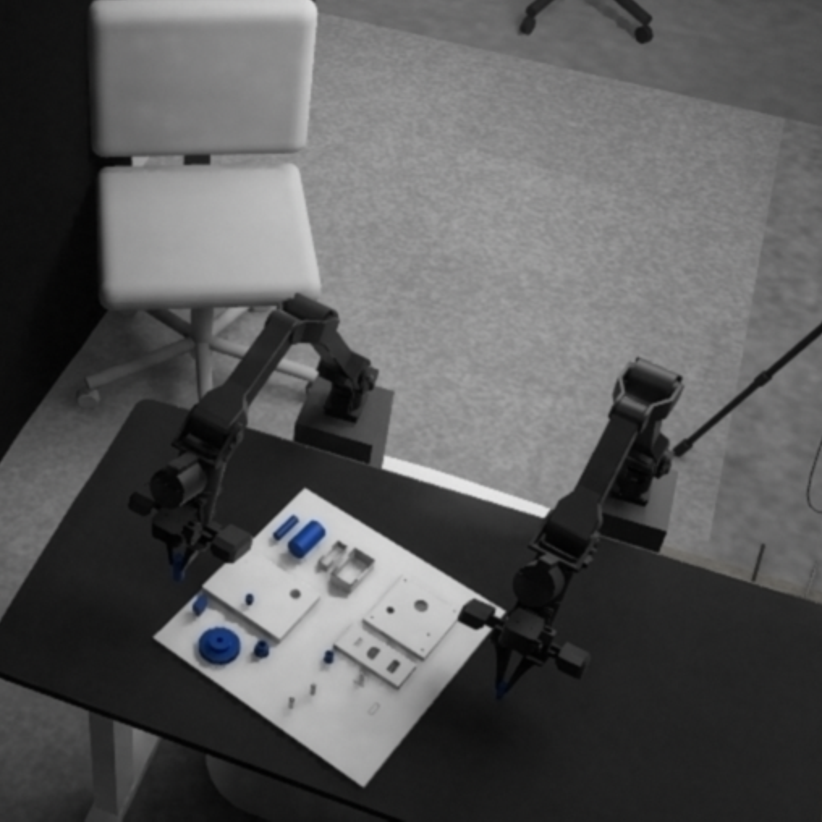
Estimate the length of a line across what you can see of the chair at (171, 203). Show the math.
Physical span ≈ 50.6 cm
Edge pixels: (97, 203), (305, 203)
Span in the image = 305 - 97 = 208 px
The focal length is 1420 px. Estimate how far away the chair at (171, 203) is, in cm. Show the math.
Depth = focal length × physical span / span in the image = 1420 × 50.6 / 208 = 345.4 cm
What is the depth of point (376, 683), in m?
2.07
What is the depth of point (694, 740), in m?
2.03
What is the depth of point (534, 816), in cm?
193.9
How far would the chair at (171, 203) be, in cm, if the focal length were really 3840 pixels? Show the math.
Depth = focal length × physical span / span in the image = 3840 × 50.6 / 208 = 934.2 cm
